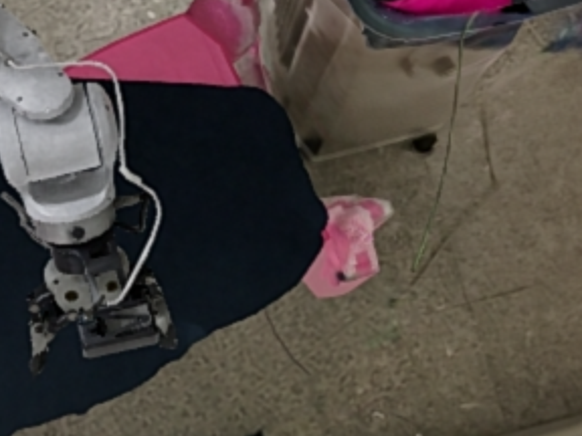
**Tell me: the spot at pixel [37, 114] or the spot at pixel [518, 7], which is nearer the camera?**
spot at pixel [37, 114]

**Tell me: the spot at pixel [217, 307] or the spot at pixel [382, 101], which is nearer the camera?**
spot at pixel [217, 307]

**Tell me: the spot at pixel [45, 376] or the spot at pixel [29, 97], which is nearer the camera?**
spot at pixel [29, 97]

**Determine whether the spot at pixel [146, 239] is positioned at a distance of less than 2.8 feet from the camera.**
no

